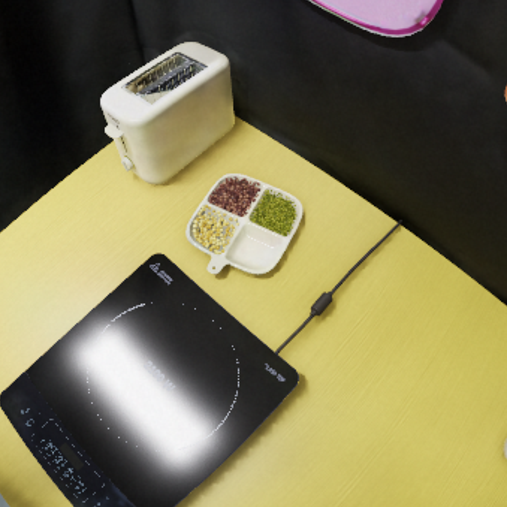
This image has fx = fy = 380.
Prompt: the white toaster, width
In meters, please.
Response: 0.243

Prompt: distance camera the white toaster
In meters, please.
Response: 0.598

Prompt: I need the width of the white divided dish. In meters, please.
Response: 0.166

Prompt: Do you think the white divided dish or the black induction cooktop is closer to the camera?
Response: black induction cooktop

